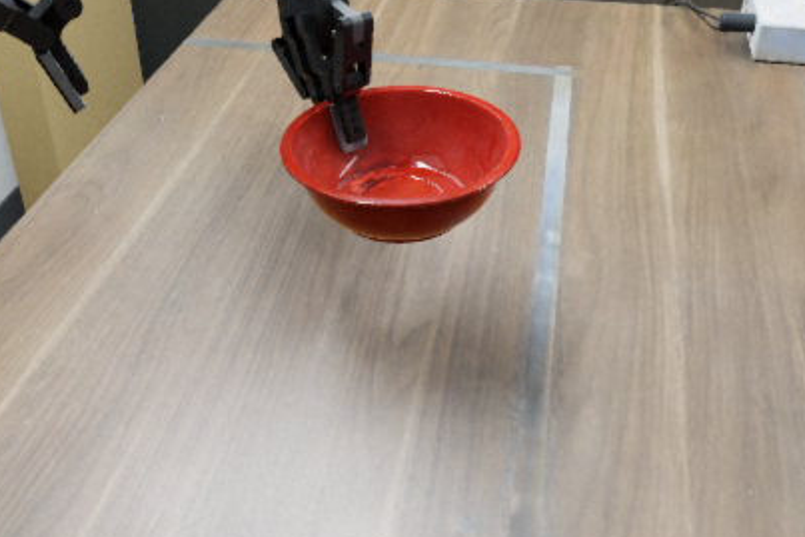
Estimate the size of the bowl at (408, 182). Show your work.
Actual size ≈ 15.1 cm
Edge pixels: (283, 164), (514, 164)
Size in pixels = 514 - 283 = 231 px
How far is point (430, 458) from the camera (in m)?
0.60
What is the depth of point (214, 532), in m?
0.56
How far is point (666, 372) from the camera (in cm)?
65.6
